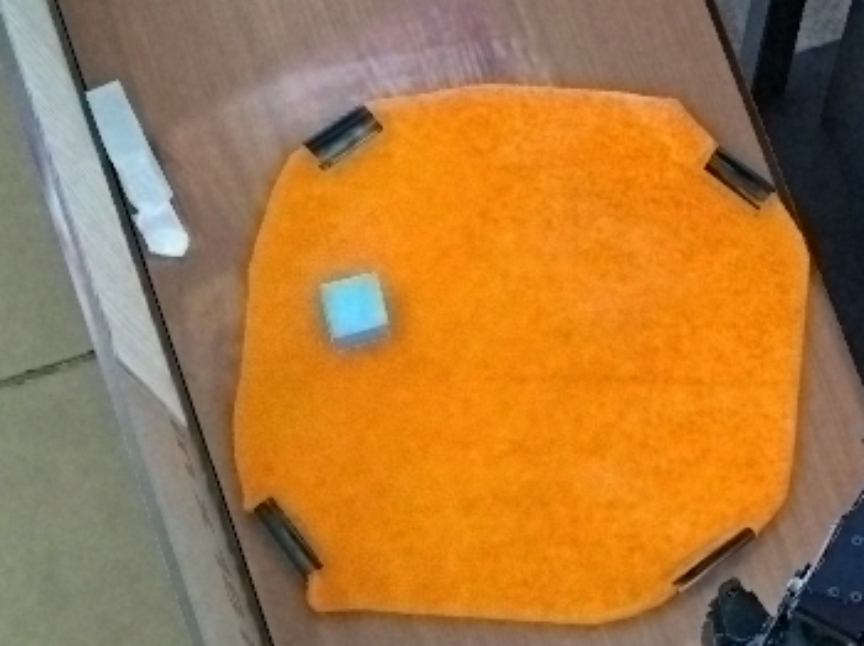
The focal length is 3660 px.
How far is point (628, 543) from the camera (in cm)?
192.8
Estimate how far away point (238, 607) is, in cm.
186.8
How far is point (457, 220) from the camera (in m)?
1.971
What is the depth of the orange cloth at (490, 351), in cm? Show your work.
True size ≈ 29.5 cm
Endpoints: (244, 338), (799, 368)
Size in pixels = √((799 − 244)² + (368 − 338)²) = 556 px
Depth = focal length × true size ÷ size in pixels = 3660 × 29.5 ÷ 556 = 194.2 cm
